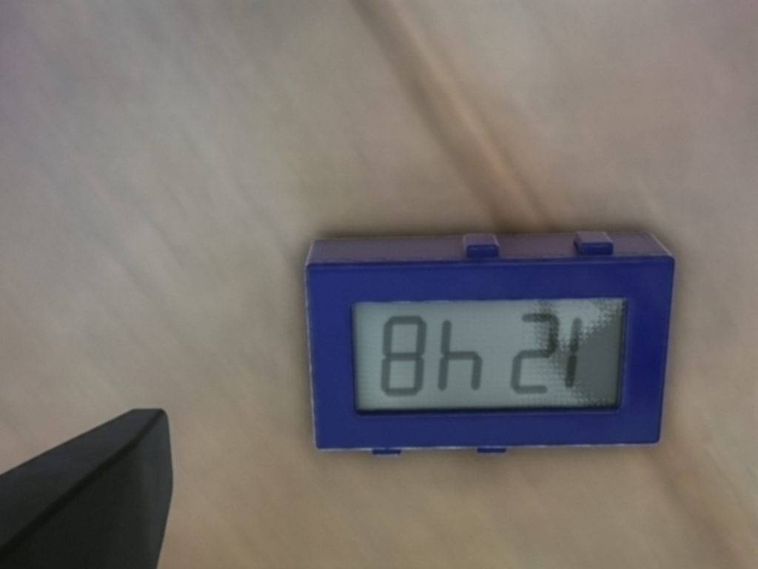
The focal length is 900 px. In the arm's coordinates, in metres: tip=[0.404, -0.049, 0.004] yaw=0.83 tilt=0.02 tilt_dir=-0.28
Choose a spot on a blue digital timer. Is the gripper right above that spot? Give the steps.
Blue digital timer: pixel (528, 317)
Where the gripper would land: (477, 324)
Gap right in the picture ≈ 0.009 m
Gap up in the picture ≈ 0.001 m
Picture right, in the arm's axes = (cos(yaw), sin(yaw)) = (cos(0.83), sin(0.83)) = (0.675, 0.738)
Picture up, in the arm's axes = (-sin(yaw), cos(yaw)) = (-0.738, 0.675)
Move = gap right · picture right + gap up · picture up = 0.009 · (0.675, 0.738) + 0.001 · (-0.738, 0.675) = (0.005, 0.007) m
Goal = tip + move = (0.404, -0.049) + (0.005, 0.007) = (0.409, -0.042) m
Length of the move = √(0.005² + 0.007²) = 0.009 m
Lined up (within 0.02 m)? 0.009 < 0.02, so yes
